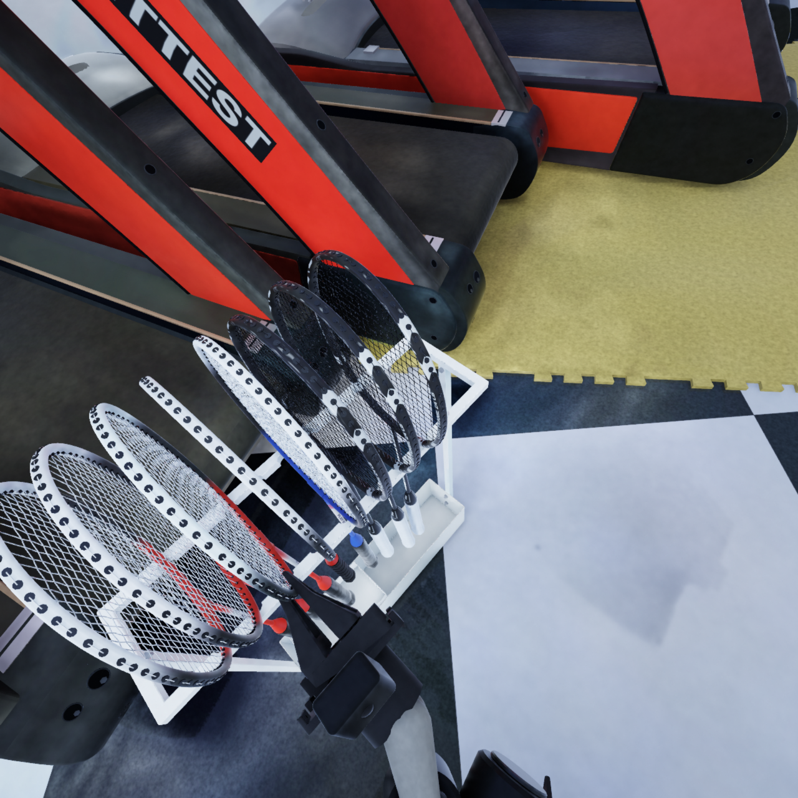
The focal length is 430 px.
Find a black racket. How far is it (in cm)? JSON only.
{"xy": [363, 276], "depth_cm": 32.4}
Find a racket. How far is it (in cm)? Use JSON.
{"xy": [45, 606], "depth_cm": 22.7}
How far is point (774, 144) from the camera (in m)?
1.354
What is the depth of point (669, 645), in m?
0.839
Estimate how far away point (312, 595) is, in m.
0.357
